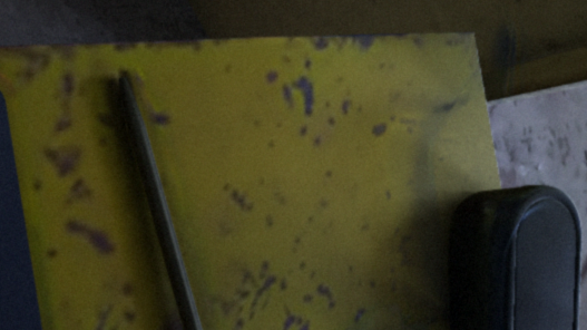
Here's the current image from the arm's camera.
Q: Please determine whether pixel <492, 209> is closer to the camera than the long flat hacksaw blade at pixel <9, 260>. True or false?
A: false
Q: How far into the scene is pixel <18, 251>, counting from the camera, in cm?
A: That's 16.3 cm.
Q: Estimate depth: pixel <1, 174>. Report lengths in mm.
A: Its depth is about 163 mm.
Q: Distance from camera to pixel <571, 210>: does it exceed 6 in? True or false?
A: true
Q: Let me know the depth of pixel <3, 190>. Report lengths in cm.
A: Pixel <3, 190> sits about 16.3 cm away.
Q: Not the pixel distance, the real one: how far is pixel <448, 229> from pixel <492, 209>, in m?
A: That's roughly 0.025 m.
